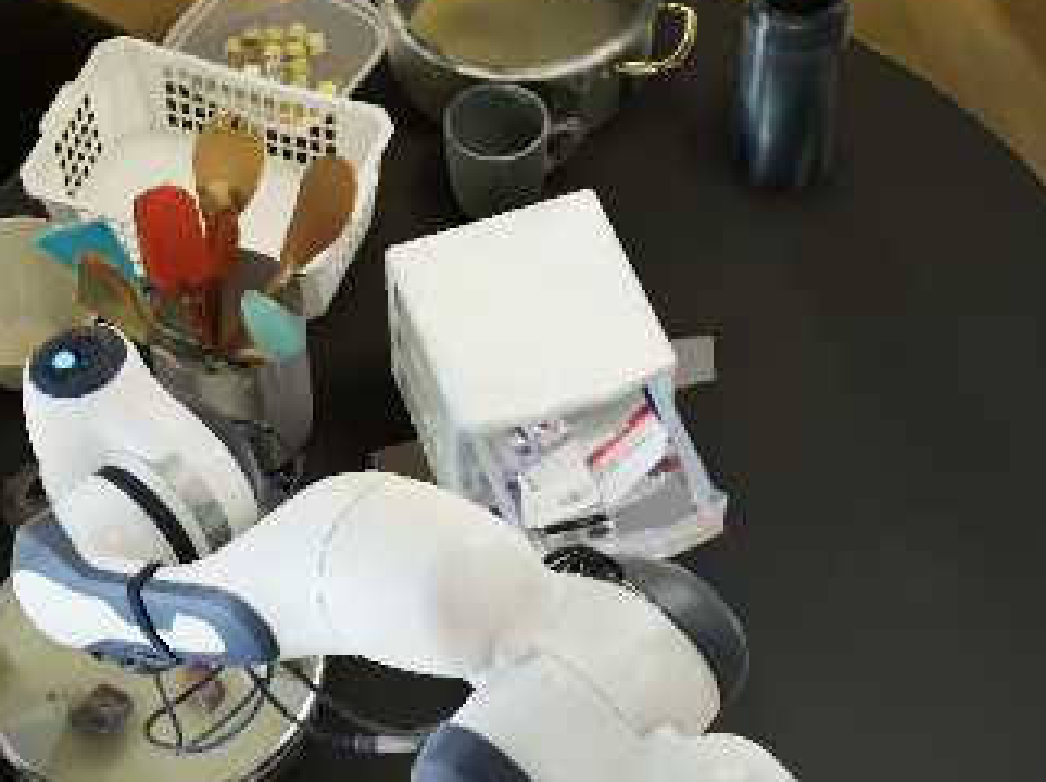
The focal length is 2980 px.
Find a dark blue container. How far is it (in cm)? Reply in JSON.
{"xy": [799, 115], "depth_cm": 253.4}
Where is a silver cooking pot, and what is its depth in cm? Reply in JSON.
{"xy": [597, 83], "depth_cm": 261.8}
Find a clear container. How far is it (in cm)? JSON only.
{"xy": [213, 21], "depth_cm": 275.1}
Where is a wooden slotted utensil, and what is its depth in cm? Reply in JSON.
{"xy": [239, 171], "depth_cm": 240.6}
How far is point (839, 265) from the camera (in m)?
2.567
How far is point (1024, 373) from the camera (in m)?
2.486
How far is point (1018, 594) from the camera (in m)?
2.362
